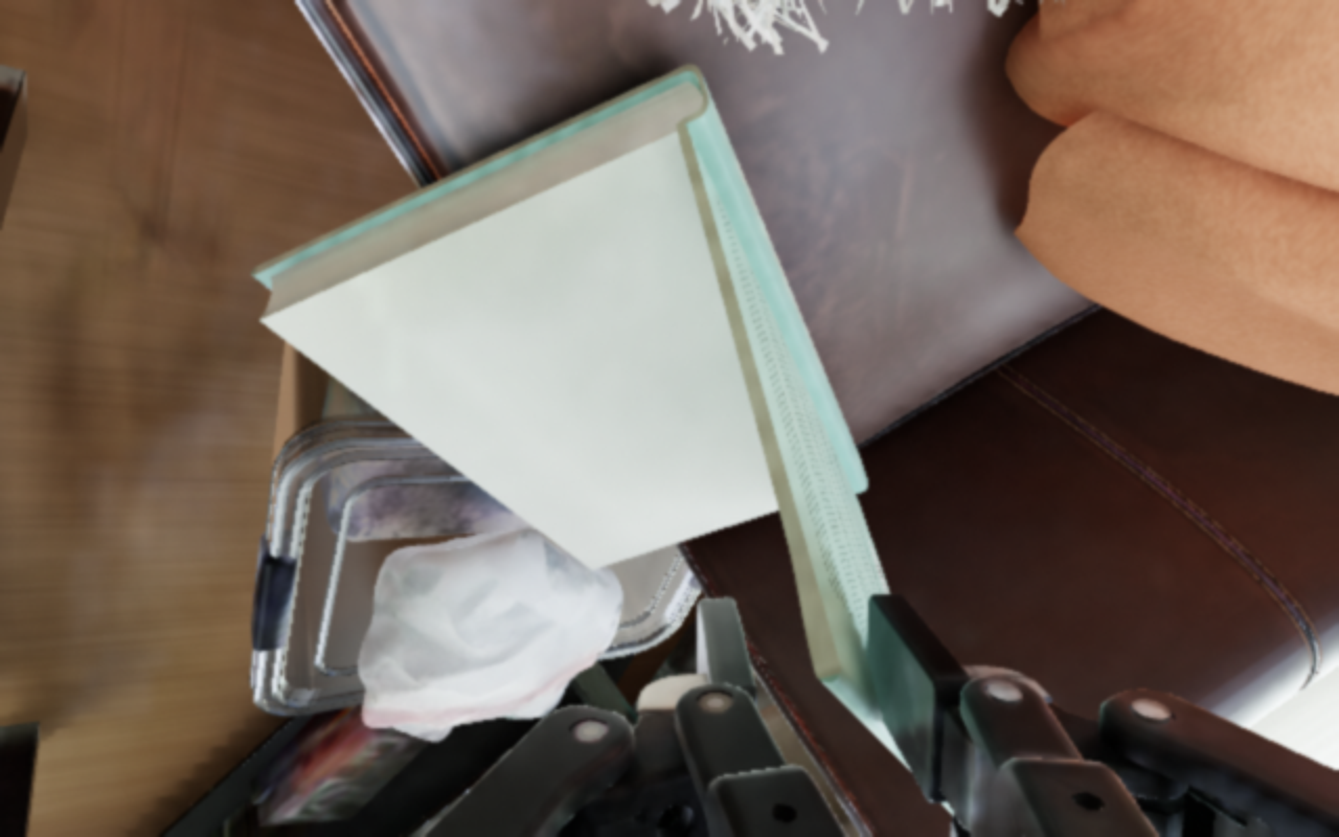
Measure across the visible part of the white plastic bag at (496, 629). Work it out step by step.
True span ≈ 21.6 cm
Endpoints: (360, 655), (621, 607)
Apparent span = √((621 - 360)² + (655 - 607)²) = 265 px
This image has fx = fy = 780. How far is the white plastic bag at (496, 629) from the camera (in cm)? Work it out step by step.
Depth = focal length × true span / apparent span = 780 × 21.6 / 265 = 63.6 cm
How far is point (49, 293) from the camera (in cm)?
66.7
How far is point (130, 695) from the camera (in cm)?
103.9
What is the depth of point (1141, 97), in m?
0.229
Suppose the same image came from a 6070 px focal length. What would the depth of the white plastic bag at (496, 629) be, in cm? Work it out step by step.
Depth = focal length × true span / apparent span = 6070 × 21.6 / 265 = 494.8 cm
